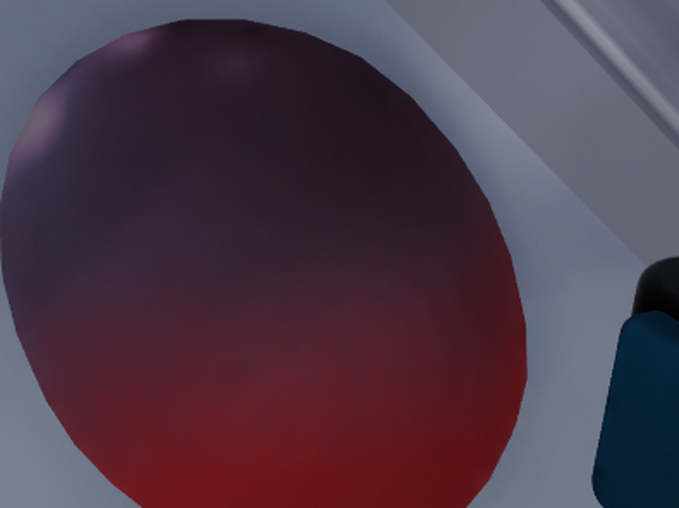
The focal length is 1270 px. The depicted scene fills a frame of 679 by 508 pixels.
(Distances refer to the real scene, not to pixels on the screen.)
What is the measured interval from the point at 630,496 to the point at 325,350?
3.6 cm

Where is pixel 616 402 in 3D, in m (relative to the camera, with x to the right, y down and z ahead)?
(0.026, 0.014, 0.121)

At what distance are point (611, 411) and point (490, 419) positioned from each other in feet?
0.088

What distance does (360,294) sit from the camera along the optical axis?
0.135m

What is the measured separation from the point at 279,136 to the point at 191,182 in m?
0.010

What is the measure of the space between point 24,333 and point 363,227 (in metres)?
0.042

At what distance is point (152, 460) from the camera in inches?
5.76

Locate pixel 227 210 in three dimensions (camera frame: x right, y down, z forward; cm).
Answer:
(-1.2, -0.5, 13.1)

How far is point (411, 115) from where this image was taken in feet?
0.464

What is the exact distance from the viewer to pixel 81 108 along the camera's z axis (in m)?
0.136

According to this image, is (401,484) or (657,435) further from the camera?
(401,484)

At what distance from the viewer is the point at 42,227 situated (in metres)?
0.136

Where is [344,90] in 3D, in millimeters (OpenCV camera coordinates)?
(1, -18, 137)

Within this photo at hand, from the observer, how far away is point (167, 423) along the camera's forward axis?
143mm

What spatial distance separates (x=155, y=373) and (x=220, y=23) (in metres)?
0.039

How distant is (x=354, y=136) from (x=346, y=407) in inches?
1.19

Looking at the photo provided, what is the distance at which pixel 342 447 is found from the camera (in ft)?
0.471

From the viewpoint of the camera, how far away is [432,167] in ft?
0.460

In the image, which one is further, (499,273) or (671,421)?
(499,273)

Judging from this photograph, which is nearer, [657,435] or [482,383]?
[657,435]

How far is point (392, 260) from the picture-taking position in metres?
0.135
